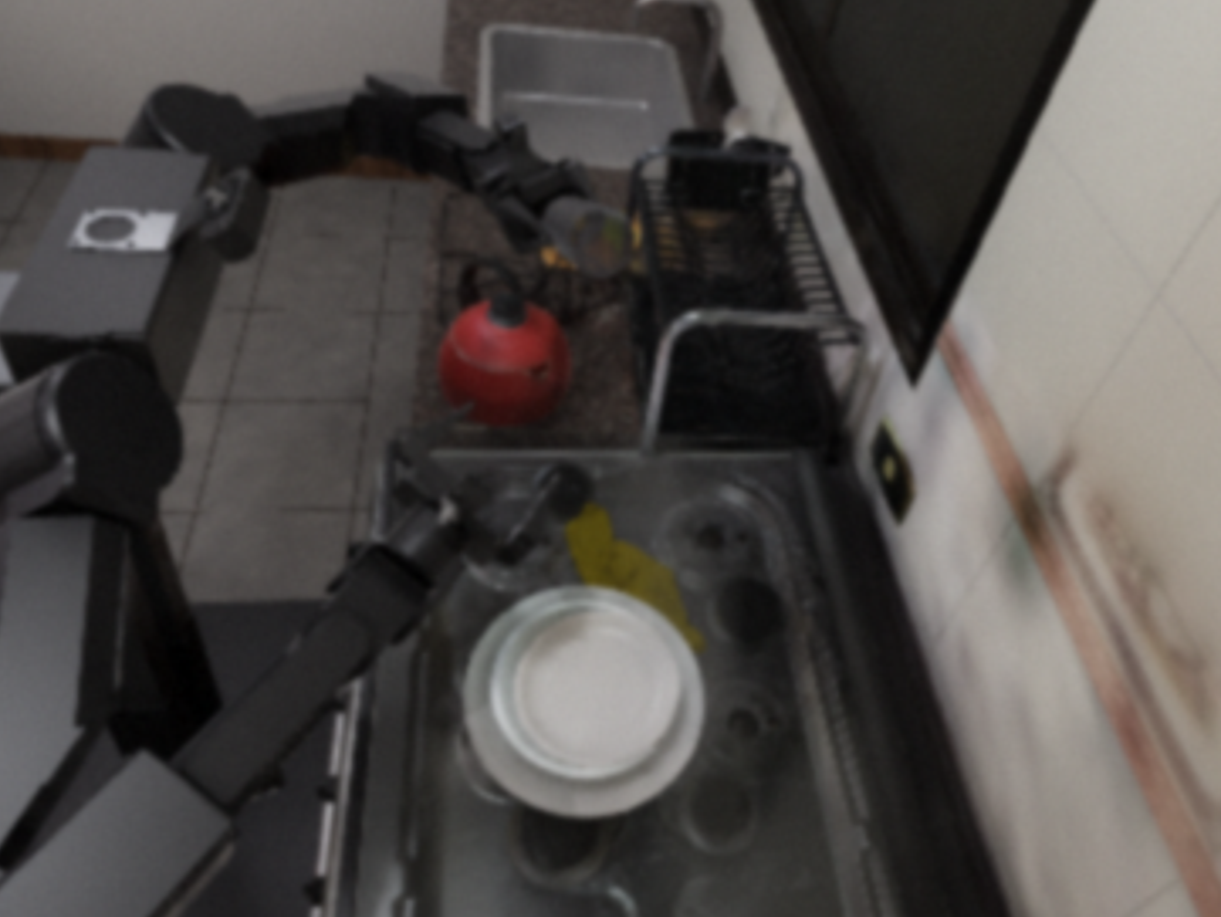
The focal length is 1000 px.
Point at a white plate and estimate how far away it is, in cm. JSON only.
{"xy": [640, 790], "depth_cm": 94.6}
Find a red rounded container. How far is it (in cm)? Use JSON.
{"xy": [502, 390], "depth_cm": 133.9}
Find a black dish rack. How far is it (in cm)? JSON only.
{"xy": [745, 174], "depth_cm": 159.1}
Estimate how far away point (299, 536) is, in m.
2.195
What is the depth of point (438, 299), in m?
1.561
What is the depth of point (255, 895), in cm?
146.8
